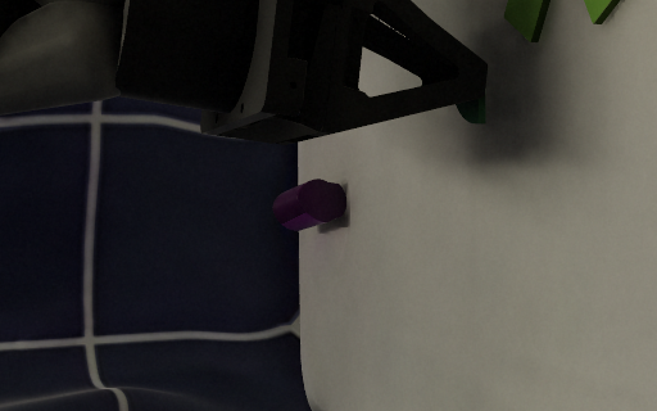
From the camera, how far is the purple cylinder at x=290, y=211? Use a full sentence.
The z-distance from the camera to the purple cylinder at x=290, y=211 is 607 mm.
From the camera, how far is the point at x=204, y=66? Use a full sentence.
The z-distance from the camera to the point at x=204, y=66 is 351 mm.
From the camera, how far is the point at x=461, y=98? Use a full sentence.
The z-distance from the camera to the point at x=461, y=98 is 392 mm.
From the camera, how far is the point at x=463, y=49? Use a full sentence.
The z-distance from the camera to the point at x=463, y=49 is 392 mm.
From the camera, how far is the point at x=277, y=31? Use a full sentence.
The z-distance from the camera to the point at x=277, y=31 is 331 mm.
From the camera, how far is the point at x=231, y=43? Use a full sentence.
The z-distance from the camera to the point at x=231, y=43 is 350 mm.
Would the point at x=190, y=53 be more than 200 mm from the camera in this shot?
yes
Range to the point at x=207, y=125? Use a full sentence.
The distance between the camera and the point at x=207, y=125 comes out to 412 mm.
